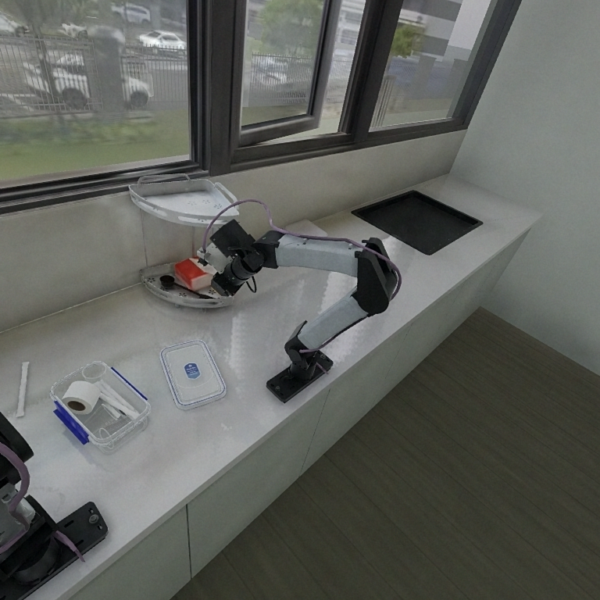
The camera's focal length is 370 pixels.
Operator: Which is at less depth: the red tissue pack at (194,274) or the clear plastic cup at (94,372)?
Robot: The clear plastic cup
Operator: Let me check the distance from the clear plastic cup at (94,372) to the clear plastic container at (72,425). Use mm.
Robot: 134 millimetres
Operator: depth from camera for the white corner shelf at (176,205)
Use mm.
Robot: 1013 millimetres
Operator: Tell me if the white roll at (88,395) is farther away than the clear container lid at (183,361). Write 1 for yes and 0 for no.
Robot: 0
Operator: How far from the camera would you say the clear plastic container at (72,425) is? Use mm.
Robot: 751 millimetres
